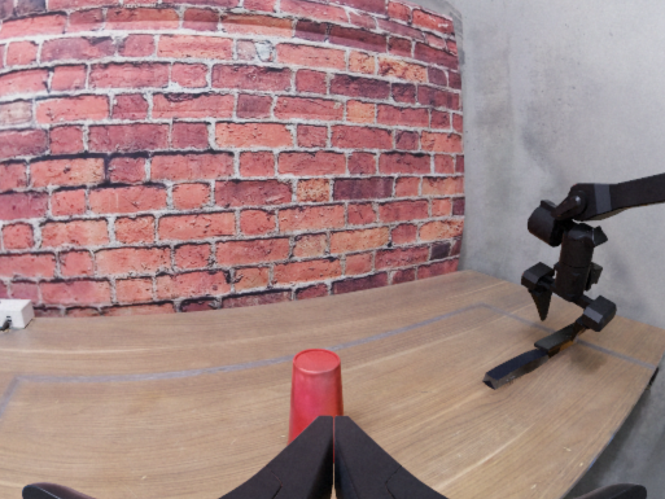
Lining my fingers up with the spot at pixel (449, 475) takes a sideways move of 13.4 centimetres right.
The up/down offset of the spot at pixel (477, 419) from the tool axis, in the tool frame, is 21.8 centimetres down.
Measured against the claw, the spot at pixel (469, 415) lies right.
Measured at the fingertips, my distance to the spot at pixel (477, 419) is 43.8 centimetres.
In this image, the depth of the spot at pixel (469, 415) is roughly 39.8 centimetres.
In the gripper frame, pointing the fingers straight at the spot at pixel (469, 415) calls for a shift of 19.6 centimetres right and 21.6 centimetres down.
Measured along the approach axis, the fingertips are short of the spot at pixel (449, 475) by 22.7 centimetres.
